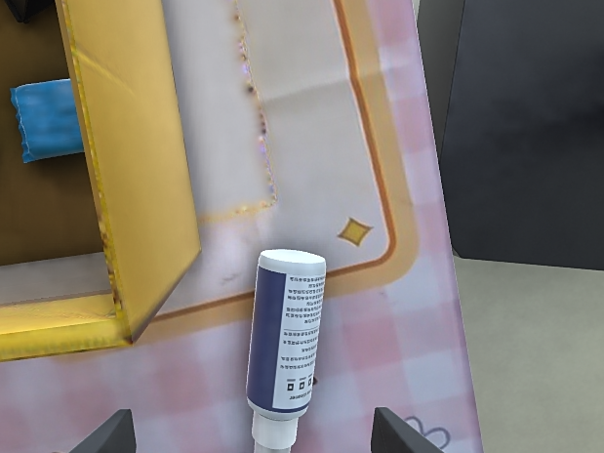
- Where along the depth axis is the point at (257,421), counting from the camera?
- The distance between the lens and the point at (257,421) is 18.9 centimetres.
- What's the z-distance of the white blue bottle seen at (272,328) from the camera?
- From the viewpoint of this photo, the white blue bottle seen at (272,328) is 17.6 centimetres away.
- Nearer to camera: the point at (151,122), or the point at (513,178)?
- Weighing the point at (151,122) against the point at (513,178) for camera distance, the nearer is the point at (151,122).
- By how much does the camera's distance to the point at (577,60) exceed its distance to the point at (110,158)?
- The extra depth of the point at (577,60) over the point at (110,158) is 62.7 centimetres.
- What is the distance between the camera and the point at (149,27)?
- Seen from the camera, the point at (149,27) lies at a depth of 14.8 centimetres.
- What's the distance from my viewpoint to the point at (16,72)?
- The distance between the lens and the point at (16,72) is 17.4 centimetres.
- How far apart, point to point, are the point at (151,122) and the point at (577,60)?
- The estimated distance from the point at (577,60) to the point at (151,122) is 78.5 centimetres.
